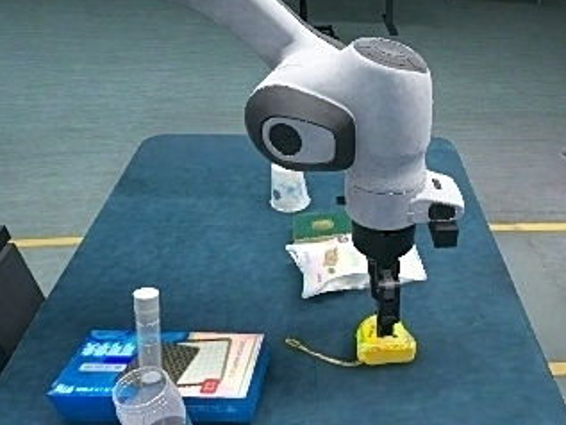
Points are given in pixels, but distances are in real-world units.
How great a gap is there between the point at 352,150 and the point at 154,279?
0.498 meters

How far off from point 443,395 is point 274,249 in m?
0.411

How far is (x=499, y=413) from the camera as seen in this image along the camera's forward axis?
0.563 metres

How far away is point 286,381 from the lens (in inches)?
26.22

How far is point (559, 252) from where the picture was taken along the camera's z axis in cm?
188.2

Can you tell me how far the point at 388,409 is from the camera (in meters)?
0.600

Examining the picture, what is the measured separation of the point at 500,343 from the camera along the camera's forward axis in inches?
25.74

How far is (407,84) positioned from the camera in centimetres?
43.6

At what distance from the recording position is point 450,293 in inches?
29.72

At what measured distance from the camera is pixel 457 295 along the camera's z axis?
749mm

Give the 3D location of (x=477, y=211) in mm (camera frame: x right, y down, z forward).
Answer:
(405, -3, 939)

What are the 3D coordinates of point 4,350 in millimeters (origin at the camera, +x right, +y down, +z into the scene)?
(-398, 227, 944)
